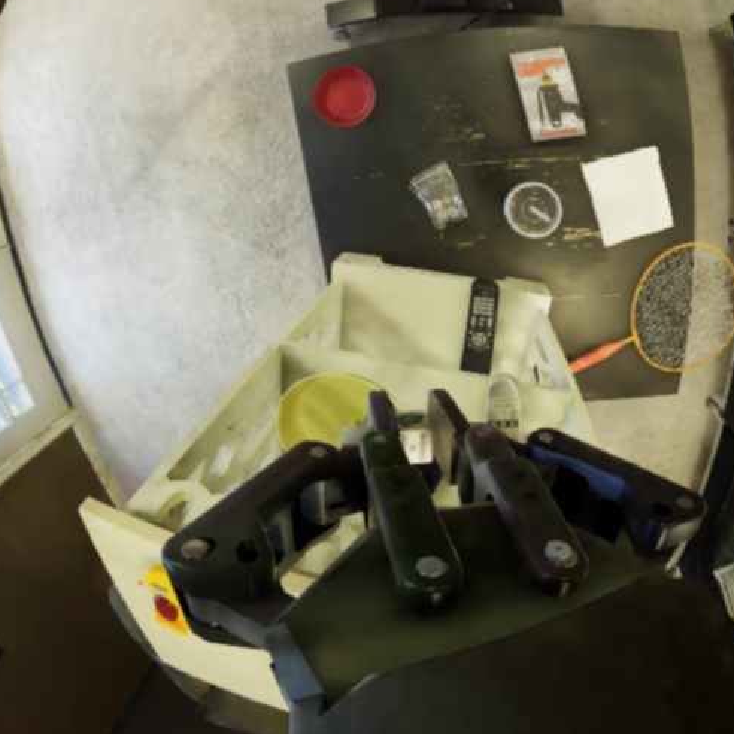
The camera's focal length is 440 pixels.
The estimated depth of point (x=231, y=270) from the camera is 1.390 m.
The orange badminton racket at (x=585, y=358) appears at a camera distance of 0.854 m.
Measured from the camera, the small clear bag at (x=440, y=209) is 0.789 m away.
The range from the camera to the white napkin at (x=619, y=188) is 0.703 m.
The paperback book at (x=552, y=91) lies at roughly 0.636 m from the camera.
